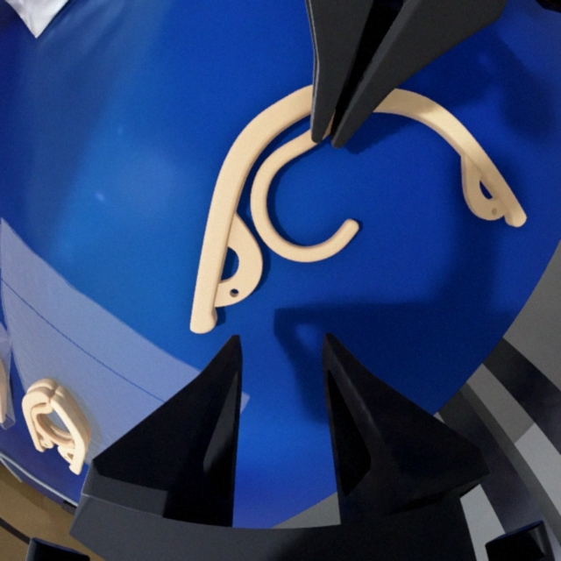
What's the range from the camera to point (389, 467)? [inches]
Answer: 1.7 inches
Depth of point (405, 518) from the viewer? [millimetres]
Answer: 29 millimetres
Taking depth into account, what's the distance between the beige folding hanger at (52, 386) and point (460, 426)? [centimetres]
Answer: 44.0 centimetres
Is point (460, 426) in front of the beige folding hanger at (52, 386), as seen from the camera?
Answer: No
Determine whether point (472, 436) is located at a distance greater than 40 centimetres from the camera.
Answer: No
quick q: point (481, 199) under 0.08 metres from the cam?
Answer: No
